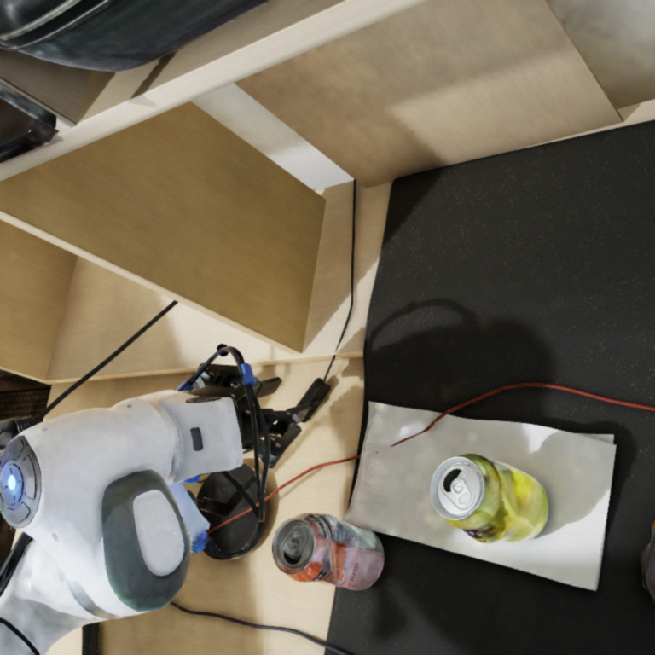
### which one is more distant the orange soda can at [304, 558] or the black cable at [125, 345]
The black cable

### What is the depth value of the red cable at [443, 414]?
80.1 cm

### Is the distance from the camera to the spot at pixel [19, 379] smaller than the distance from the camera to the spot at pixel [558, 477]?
No

